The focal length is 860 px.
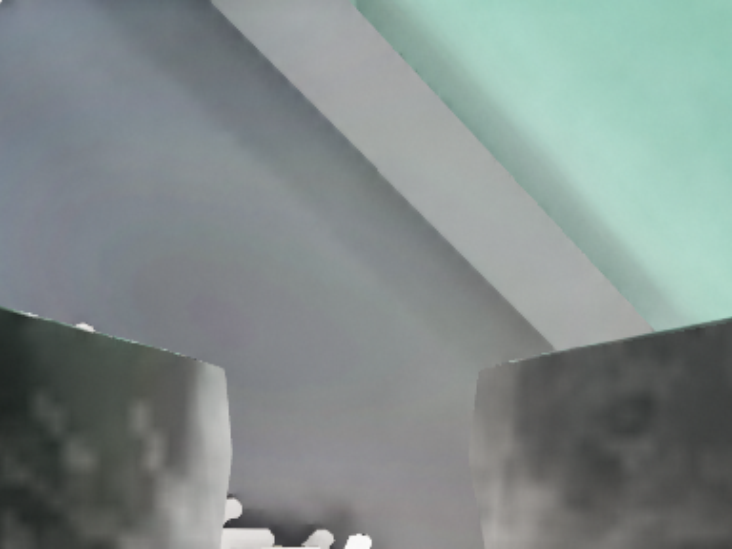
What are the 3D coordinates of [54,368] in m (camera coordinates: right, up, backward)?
(-0.013, -0.004, -0.034)

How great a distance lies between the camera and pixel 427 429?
0.141 m

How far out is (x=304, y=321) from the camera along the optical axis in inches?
5.19

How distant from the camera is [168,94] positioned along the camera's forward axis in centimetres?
11.8

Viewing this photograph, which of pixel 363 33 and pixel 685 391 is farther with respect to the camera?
pixel 363 33

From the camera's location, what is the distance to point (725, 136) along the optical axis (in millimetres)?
131

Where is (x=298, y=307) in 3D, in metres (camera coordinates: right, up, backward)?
(-0.010, -0.005, -0.131)

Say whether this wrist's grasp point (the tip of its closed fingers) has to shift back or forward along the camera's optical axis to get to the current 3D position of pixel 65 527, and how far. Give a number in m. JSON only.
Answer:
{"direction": "back", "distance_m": 0.048}

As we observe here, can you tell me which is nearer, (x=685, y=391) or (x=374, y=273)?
(x=685, y=391)

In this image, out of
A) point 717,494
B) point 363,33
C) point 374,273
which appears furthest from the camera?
point 374,273

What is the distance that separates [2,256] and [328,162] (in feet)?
0.163

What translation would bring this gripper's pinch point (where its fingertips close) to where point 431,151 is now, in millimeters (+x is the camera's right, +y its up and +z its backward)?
(10, 30, -31)

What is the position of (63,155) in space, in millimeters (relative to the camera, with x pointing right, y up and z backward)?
(-43, 17, -119)

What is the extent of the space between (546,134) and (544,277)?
0.071 ft

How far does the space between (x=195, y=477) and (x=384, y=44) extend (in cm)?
6.5

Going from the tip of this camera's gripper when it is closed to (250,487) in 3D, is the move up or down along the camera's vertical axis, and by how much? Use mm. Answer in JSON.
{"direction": "down", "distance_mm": 22}

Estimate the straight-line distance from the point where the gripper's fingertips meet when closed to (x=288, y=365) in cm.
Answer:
5.1

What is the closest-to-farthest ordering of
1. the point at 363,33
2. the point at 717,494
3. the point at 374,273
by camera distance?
the point at 717,494
the point at 363,33
the point at 374,273

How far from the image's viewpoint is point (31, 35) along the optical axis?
113 mm

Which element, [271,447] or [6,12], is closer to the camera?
[6,12]

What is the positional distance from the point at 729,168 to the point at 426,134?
0.051 meters

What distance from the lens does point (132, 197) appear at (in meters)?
0.122

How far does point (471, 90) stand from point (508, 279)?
0.028m

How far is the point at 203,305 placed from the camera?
0.129 m

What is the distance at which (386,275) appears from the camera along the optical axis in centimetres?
13.0

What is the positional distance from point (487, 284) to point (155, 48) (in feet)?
0.195

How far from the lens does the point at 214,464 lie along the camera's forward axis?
2.88 inches
